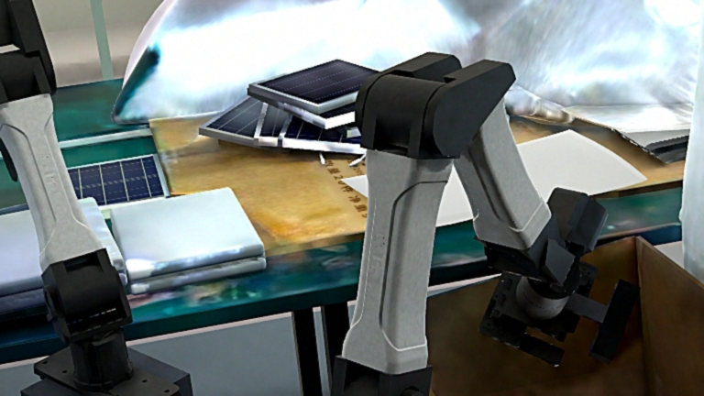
> Depth of the white rectangular slab near (x=210, y=229) from the viewer?
1.7 m
> Depth of the black solar panel near (x=332, y=79) from the viewer?
2.1 m
> Depth of the surface at (x=610, y=239) from the viewer?
1.7 m
> Depth of the surface at (x=410, y=230) from the viewer?
1.1 m
> Depth of the surface at (x=264, y=197) from the viewer?
1.9 m
> Depth of the surface at (x=201, y=224) from the viewer?
1.7 m
> The black solar panel near (x=332, y=79) to the white rectangular slab near (x=210, y=229), how far?
0.5 m
